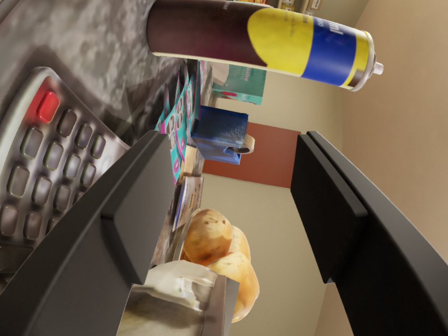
which closer to fingertip, the spot at pixel (x=228, y=120) or the spot at pixel (x=224, y=52)
a: the spot at pixel (x=228, y=120)
b: the spot at pixel (x=224, y=52)
=> b
What about the spot at pixel (x=221, y=40), within 0.06 m of the jaw tips?
a: No
b: Yes
=> a
